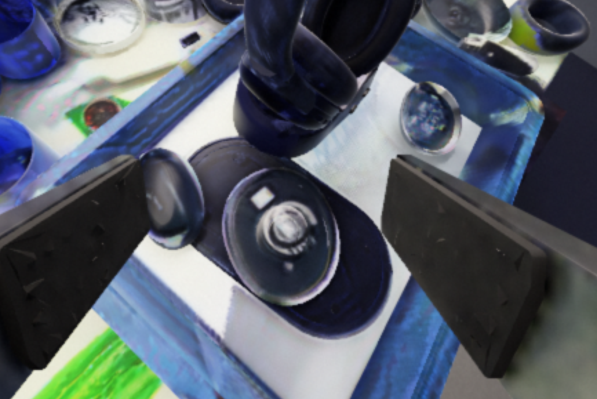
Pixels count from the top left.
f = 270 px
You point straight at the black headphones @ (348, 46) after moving 0.068 metres right and 0.057 metres up.
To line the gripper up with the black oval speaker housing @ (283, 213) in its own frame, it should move 0.012 metres right and 0.060 metres down.
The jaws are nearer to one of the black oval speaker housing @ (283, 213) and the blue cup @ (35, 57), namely the black oval speaker housing.
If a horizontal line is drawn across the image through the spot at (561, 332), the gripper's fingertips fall above it.
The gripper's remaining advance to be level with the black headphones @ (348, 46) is 0.172 metres.
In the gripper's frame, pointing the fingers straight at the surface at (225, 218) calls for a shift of 0.029 metres left and 0.064 metres down.
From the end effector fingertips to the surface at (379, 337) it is 0.171 metres.
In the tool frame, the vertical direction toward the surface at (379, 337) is down.
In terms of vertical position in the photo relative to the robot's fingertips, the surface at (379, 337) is further down.
